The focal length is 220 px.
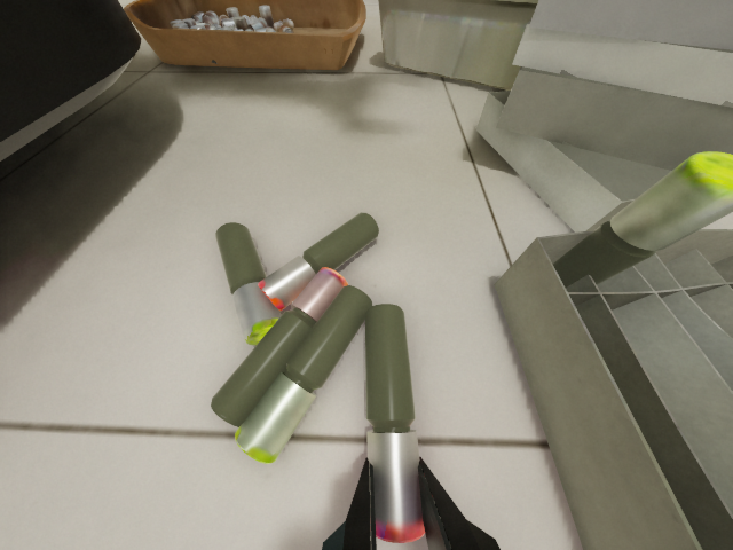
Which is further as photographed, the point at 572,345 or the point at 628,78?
the point at 628,78

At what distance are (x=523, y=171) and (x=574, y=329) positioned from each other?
6.19 inches

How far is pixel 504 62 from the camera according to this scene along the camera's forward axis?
25.1 centimetres

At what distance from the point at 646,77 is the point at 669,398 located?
0.533 feet

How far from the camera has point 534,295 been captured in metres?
0.102

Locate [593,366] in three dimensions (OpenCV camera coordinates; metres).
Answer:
(0.077, 0.031, 0.075)

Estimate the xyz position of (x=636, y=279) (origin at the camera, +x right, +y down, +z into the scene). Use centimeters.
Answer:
(12.6, 0.2, 10.3)

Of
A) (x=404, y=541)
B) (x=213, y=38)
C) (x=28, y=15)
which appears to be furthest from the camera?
(x=213, y=38)

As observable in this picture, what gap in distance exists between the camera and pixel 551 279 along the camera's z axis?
3.62 inches

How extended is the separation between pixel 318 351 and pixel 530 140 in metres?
0.216

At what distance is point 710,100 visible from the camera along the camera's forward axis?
0.375ft

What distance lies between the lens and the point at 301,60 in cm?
30.0

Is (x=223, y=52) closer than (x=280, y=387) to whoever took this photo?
No

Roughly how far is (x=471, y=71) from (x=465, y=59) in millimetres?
15

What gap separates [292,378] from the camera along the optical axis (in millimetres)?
94

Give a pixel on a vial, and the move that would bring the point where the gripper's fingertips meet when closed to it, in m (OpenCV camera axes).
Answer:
(389, 450), offset (-0.002, -0.011, -0.009)

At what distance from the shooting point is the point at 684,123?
0.409 ft

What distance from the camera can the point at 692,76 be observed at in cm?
11.2
